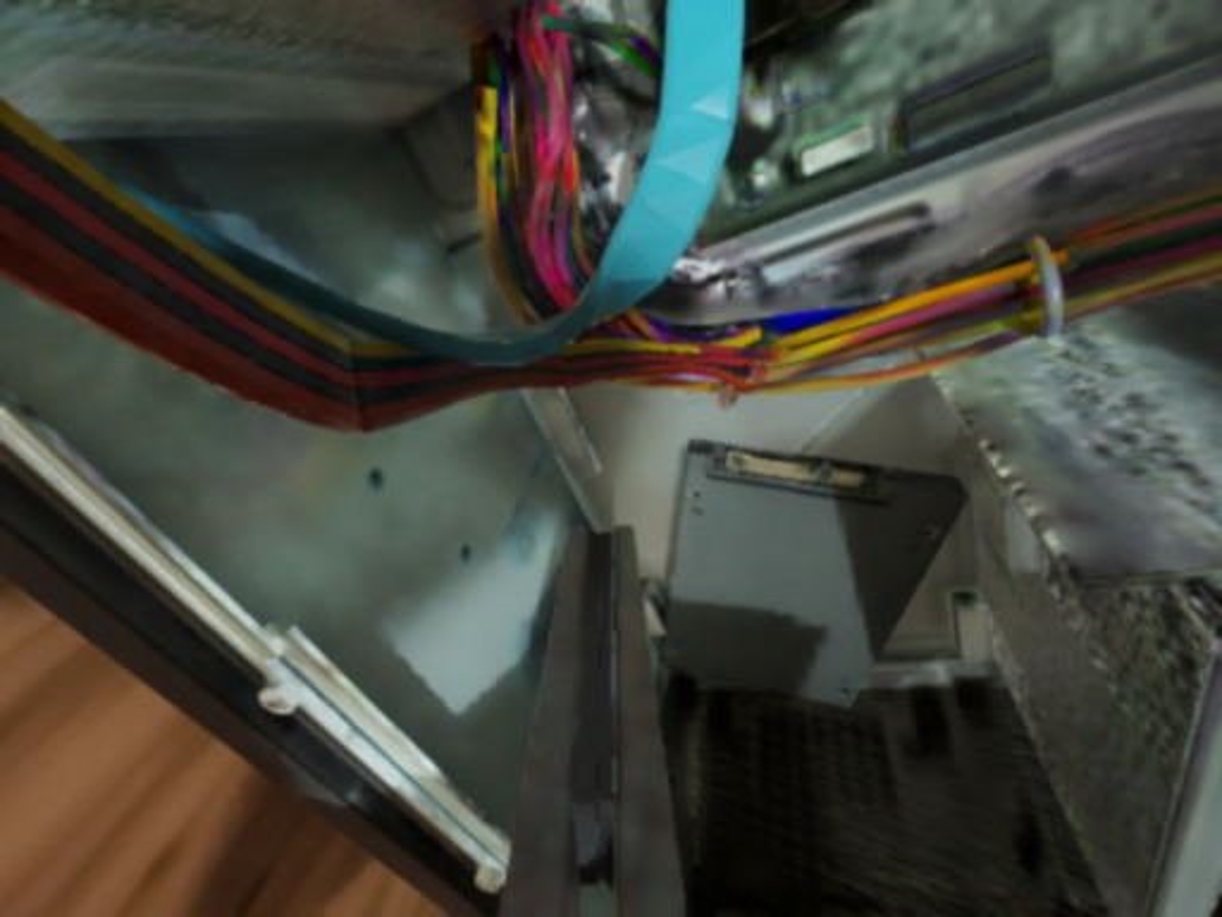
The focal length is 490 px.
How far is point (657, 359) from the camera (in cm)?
7.5
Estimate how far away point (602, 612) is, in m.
0.087
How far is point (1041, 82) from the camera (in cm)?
7.7
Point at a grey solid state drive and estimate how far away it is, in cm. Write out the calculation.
Location: (824, 569)
Edges: (673, 558), (913, 593)
Span in pixels = √((913 - 673)² + (593 - 558)²) = 243 px
Actual span ≈ 7.1 cm
Distance = focal length · actual span / span in pixels = 490 · 7.1 / 243 = 14.3 cm
